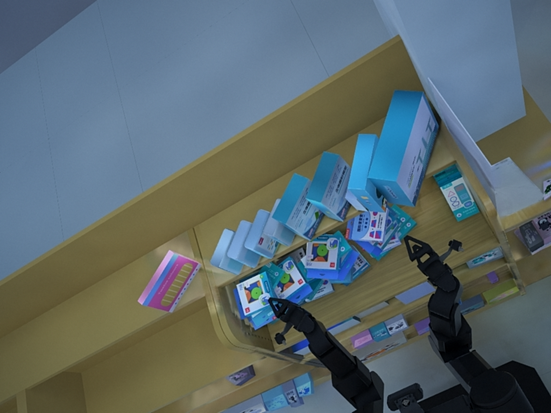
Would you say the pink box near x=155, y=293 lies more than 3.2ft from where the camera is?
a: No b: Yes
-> b: Yes
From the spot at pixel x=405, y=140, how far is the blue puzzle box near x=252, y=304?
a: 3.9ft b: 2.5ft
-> b: 2.5ft
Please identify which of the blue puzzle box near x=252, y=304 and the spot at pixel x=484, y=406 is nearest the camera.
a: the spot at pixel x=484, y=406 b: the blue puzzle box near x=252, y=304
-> a: the spot at pixel x=484, y=406
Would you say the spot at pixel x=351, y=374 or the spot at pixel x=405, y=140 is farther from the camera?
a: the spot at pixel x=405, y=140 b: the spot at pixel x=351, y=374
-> b: the spot at pixel x=351, y=374
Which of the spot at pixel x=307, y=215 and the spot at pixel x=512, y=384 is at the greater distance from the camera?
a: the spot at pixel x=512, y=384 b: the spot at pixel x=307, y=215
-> b: the spot at pixel x=307, y=215
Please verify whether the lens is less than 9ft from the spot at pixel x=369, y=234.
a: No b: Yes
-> b: Yes
